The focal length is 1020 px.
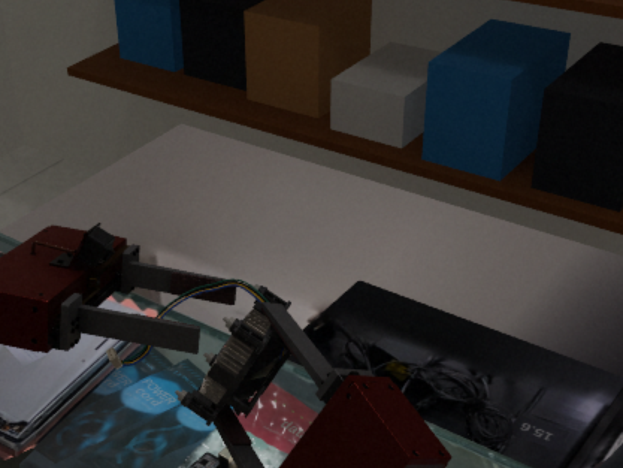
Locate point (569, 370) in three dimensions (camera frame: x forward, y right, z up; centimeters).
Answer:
(126.0, 30.0, -16.2)

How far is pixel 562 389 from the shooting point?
4.034 feet

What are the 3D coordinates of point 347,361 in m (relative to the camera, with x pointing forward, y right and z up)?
(1.267, 0.041, -0.157)

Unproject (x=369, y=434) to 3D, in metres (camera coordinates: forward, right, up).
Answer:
(0.669, 0.036, -0.130)

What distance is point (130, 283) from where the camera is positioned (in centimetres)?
85.1

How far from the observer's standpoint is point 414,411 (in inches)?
27.40

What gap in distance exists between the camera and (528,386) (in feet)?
4.044

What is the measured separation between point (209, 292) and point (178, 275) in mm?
30

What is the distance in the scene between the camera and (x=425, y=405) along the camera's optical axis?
1200 mm

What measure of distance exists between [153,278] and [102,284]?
0.044 m

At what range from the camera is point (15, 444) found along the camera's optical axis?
0.940 meters

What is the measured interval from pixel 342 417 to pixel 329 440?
19 millimetres

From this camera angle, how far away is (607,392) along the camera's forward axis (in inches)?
48.29

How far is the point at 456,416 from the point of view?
3.891 ft

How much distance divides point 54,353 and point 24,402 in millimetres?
80

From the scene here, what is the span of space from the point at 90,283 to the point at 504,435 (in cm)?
56.1

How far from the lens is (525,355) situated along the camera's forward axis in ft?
4.207
